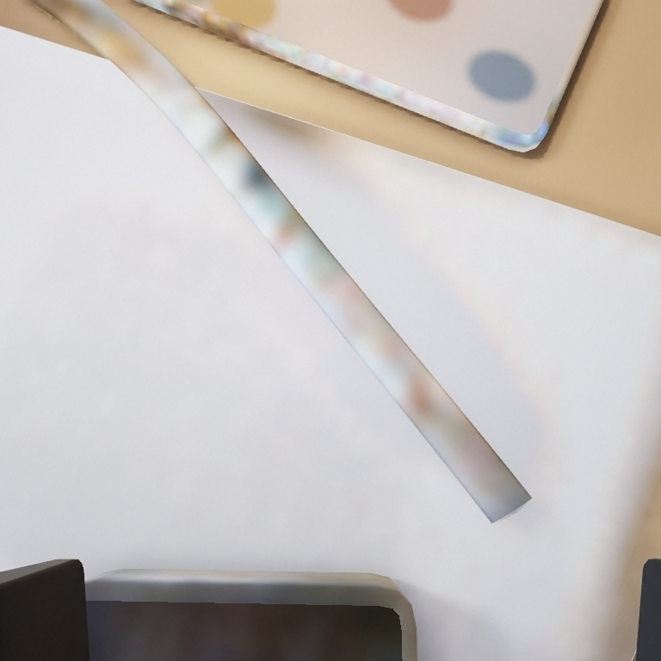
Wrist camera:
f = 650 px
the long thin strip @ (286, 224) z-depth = 137 mm
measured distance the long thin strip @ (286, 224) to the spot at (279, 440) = 45 mm
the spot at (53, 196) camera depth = 139 mm
